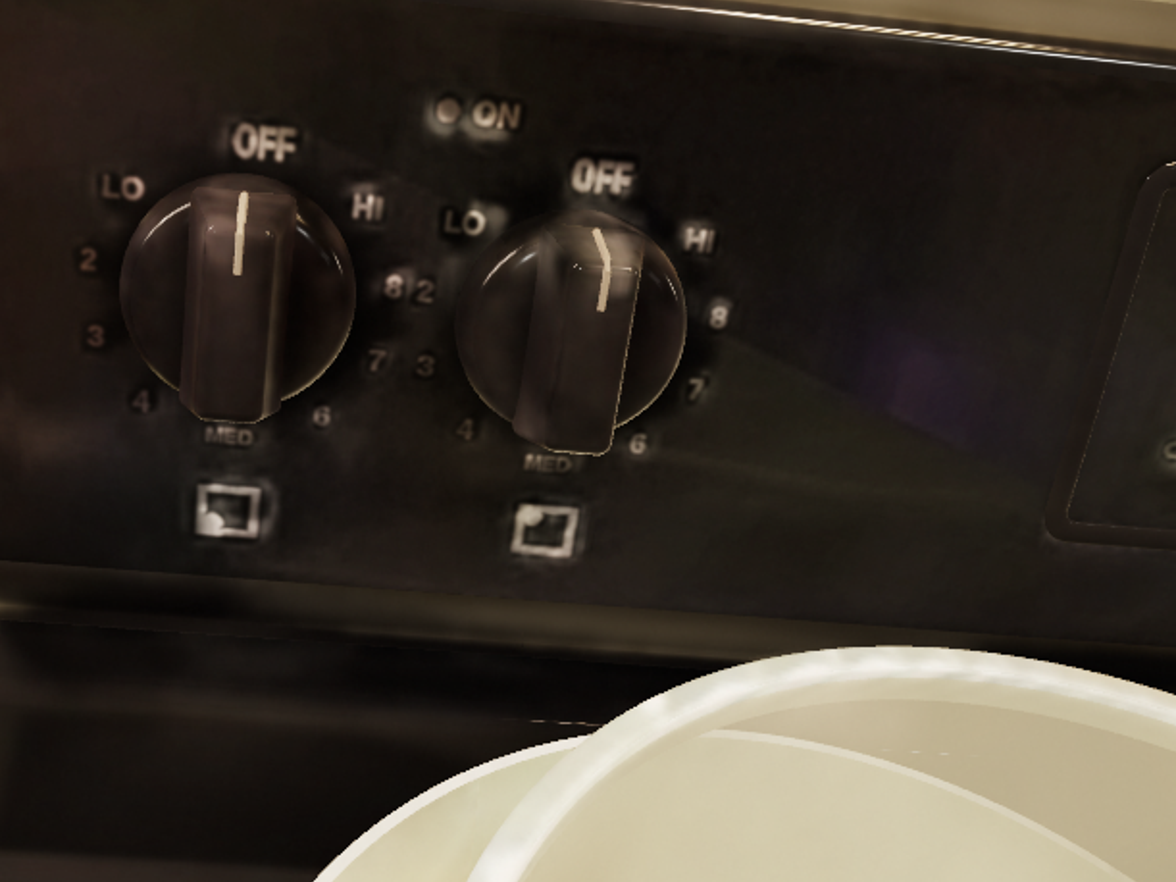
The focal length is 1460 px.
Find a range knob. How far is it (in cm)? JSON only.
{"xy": [547, 320], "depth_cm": 30.5}
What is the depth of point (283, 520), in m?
0.341
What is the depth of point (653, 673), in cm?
42.6
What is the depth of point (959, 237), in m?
0.323
